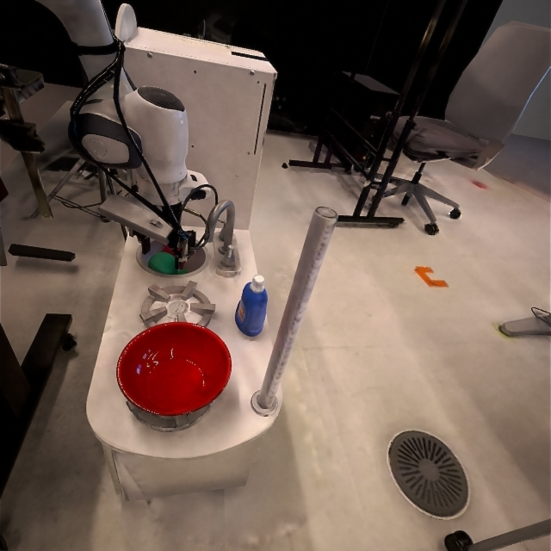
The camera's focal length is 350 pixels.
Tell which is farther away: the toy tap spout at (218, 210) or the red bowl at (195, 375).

the toy tap spout

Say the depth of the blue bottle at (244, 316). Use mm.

around 634 mm

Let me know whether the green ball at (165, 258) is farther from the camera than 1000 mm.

no

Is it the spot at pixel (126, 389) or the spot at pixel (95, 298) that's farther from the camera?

the spot at pixel (95, 298)

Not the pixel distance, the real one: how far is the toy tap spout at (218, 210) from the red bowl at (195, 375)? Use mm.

around 321 mm

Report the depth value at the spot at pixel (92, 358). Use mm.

around 1039 mm

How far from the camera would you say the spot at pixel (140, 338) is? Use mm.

around 524 mm

